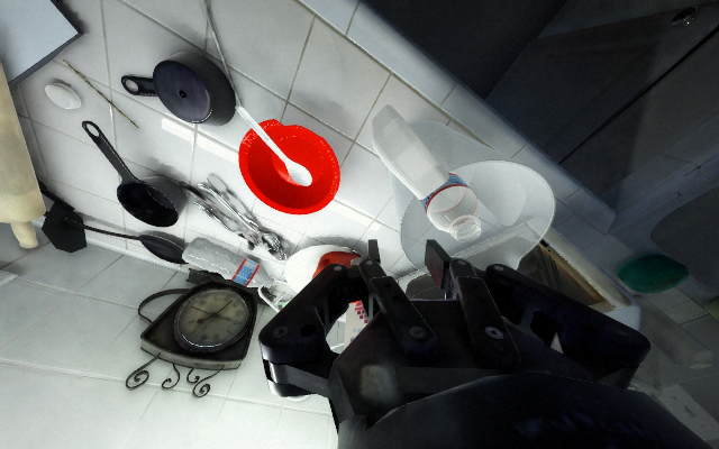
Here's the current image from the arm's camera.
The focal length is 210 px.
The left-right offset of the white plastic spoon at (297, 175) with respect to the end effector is 5.7 inches to the left.
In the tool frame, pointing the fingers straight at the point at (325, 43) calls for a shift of 3.1 inches to the left and 8.3 inches up.
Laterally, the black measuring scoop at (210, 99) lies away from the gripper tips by 8.9 inches to the left.
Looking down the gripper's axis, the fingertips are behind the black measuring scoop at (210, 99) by 5.7 inches.
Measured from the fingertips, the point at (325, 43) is 11.0 inches away.
